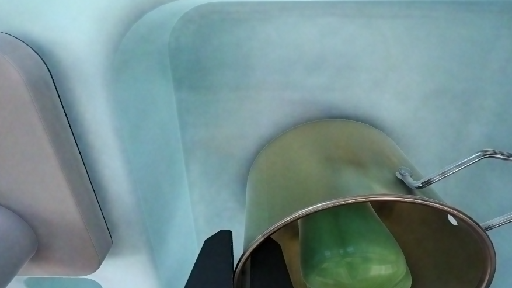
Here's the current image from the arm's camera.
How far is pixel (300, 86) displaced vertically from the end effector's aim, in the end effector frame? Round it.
Up: 6cm.

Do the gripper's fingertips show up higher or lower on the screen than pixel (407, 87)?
Lower.

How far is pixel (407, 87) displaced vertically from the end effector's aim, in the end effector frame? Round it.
Up: 6cm.

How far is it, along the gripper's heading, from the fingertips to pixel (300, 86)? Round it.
5cm.

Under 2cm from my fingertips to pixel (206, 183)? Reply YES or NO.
NO.

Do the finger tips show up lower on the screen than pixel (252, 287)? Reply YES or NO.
NO.

